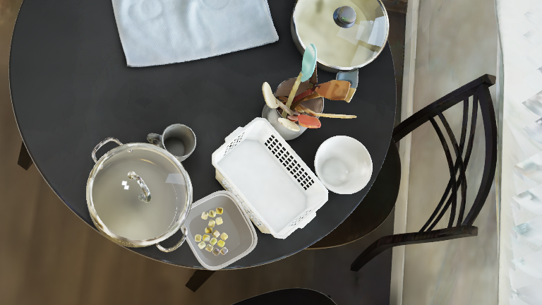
- what is distance of the gray mug at (x=180, y=147) to the camera
In metres, please. Number only.
= 2.74
- Checking: how far is the white bowl at (x=339, y=157) from my camera right now? In metres, please. Number only.
= 2.83
- Report the depth value at the turquoise utensil at (x=310, y=51). In metres, please. Number only.
= 2.64
- What is the distance between the camera and the surface at (x=29, y=3)? In metres, please. Number only.
= 2.74
